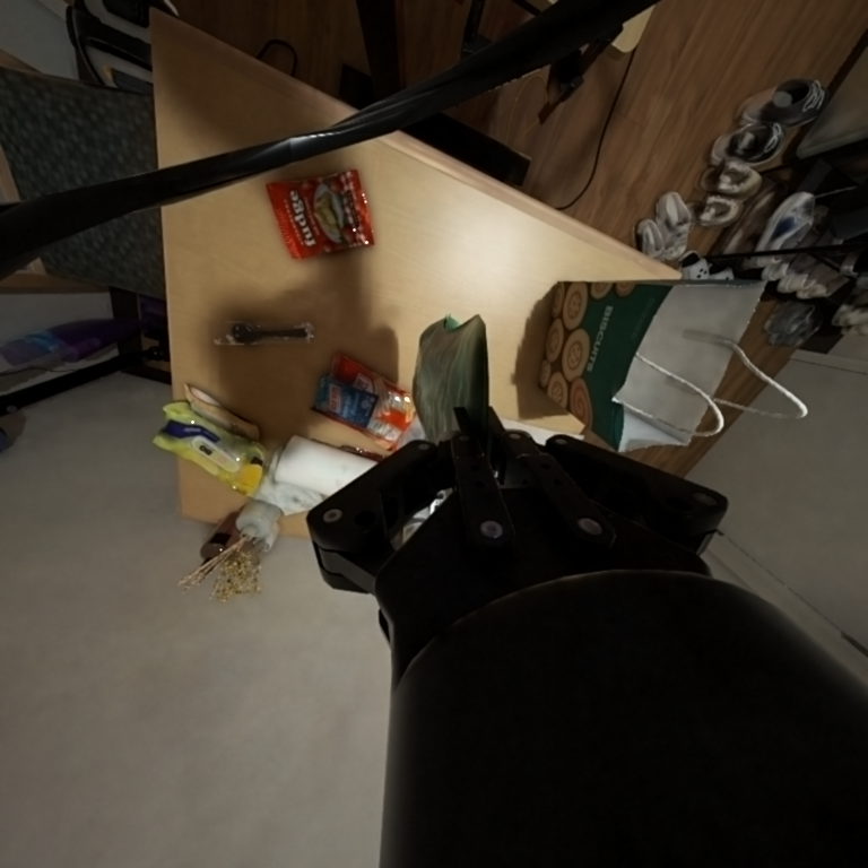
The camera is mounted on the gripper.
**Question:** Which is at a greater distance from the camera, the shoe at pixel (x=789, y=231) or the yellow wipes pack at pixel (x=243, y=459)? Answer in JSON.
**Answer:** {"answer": "shoe"}

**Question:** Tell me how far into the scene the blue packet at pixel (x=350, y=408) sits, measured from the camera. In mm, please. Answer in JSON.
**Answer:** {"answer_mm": 603}

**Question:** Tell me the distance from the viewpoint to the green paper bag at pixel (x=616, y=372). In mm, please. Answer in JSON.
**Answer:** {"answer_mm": 374}

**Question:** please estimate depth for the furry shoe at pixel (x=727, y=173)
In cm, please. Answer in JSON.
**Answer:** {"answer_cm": 109.2}

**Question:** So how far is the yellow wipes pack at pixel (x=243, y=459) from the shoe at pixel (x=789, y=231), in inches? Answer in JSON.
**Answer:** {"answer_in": 70.8}

